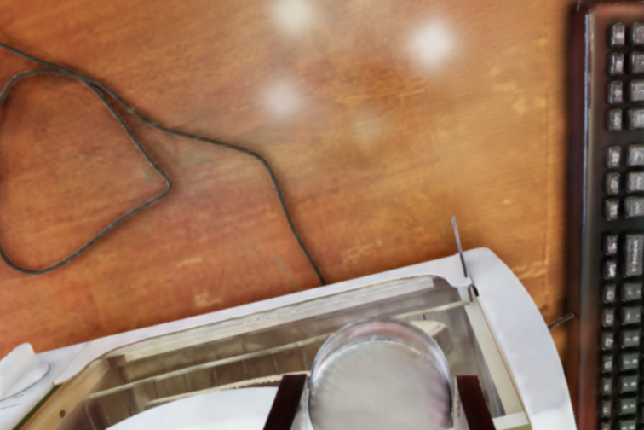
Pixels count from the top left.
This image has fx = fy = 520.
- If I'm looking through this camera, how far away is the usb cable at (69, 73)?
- 14.4 in or so.
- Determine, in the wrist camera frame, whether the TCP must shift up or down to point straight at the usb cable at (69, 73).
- Up.
